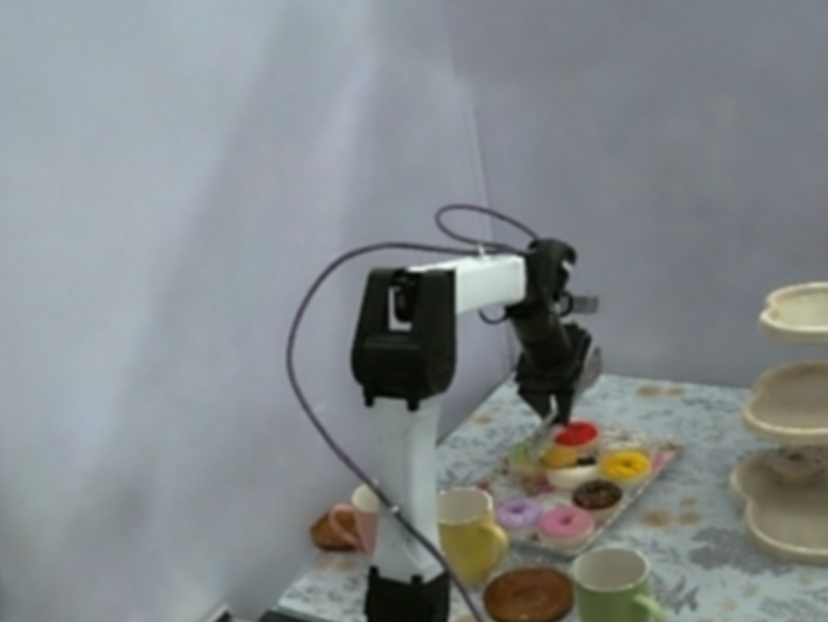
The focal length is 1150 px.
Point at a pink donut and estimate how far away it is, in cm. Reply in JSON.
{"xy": [571, 529], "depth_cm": 143.4}
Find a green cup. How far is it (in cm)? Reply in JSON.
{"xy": [606, 607], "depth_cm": 121.2}
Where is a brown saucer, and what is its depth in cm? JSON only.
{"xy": [515, 589], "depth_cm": 139.1}
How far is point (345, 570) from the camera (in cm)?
152.1
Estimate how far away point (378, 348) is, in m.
1.16
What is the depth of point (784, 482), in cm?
147.7
